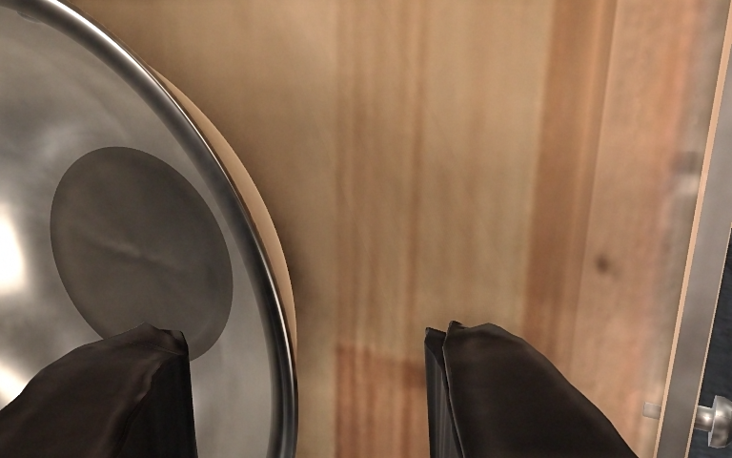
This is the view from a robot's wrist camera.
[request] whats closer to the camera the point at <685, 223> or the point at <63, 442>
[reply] the point at <63, 442>
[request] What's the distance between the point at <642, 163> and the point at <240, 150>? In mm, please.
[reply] 61 mm
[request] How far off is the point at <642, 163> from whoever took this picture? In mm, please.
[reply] 90 mm
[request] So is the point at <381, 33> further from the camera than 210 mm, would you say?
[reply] nope
